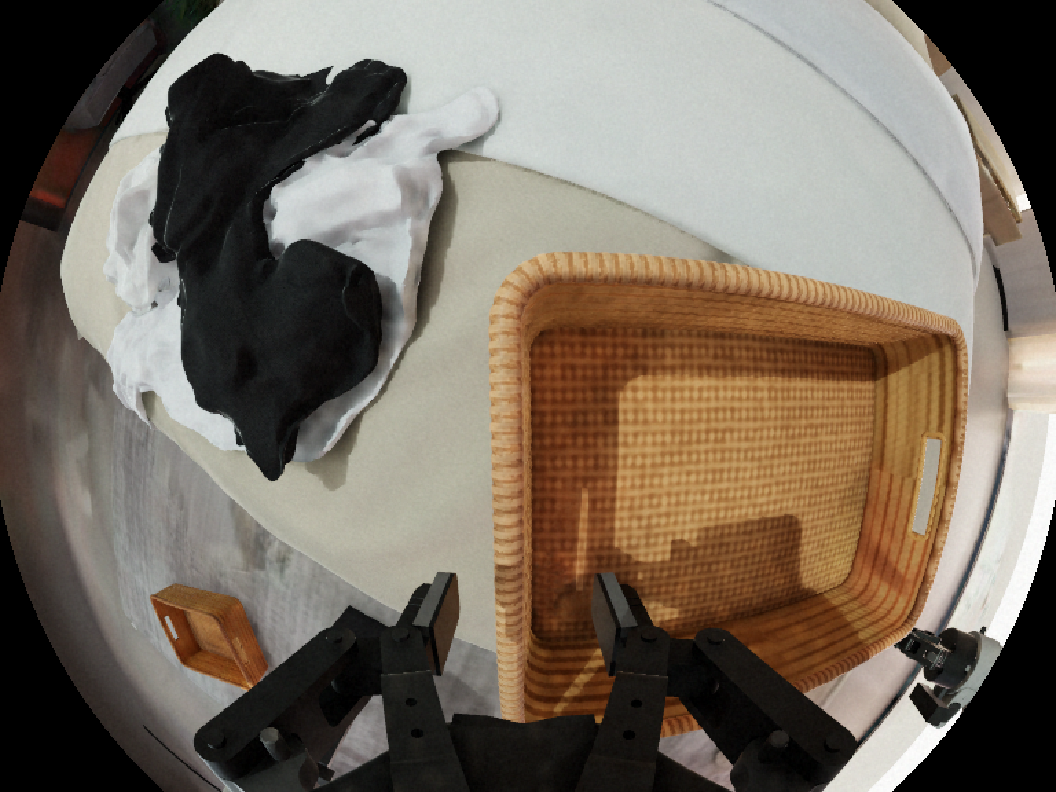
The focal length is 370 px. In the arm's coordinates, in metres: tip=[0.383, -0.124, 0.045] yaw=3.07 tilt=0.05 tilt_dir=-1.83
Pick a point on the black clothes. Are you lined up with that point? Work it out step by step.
Black clothes: at (275, 340)
Spot straight below the gripper: (525, 517)
Error right in the image ~ -0.179 m
Error up in the image ~ 0.117 m
Image right, in the arm's axes = (cos(yaw), sin(yaw)) = (cos(3.07), sin(3.07)) = (-0.997, 0.072)
Image up, in the arm's axes = (-sin(yaw), cos(yaw)) = (-0.072, -0.997)
Move = error right * image right + error up * image up = -0.179 * (-0.997, 0.072) + 0.117 * (-0.072, -0.997) = (0.170, -0.130) m
New position = tip + move = (0.383, -0.124) + (0.170, -0.130) = (0.553, -0.254) m
Distance to move = sqrt(0.170**2 + (-0.130)**2) = 0.214 m
Lined up (within 0.02 m)? 0.214 >= 0.02, so no
